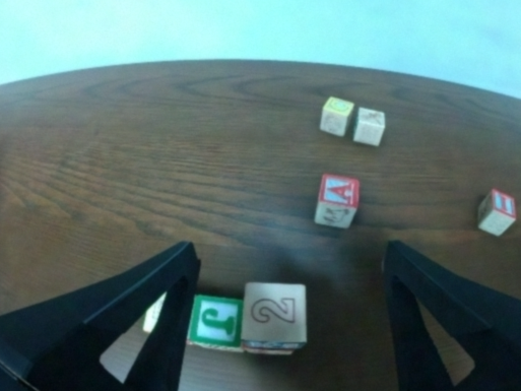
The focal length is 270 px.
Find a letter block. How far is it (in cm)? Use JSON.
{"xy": [335, 194], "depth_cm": 20.3}
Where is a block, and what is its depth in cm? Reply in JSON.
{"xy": [337, 118], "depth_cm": 28.9}
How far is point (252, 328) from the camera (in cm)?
10.4
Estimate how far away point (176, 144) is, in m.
0.280
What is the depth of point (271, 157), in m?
0.272
